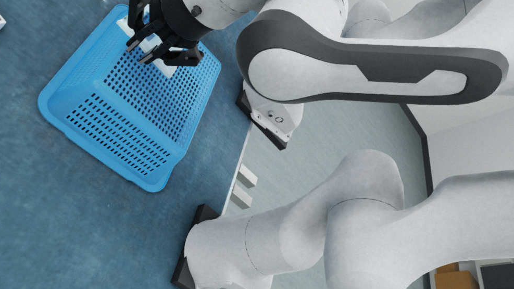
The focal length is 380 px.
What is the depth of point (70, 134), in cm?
63.3
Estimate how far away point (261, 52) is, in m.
0.372
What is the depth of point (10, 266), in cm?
51.3
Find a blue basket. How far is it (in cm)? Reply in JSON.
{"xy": [85, 78], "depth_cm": 60.0}
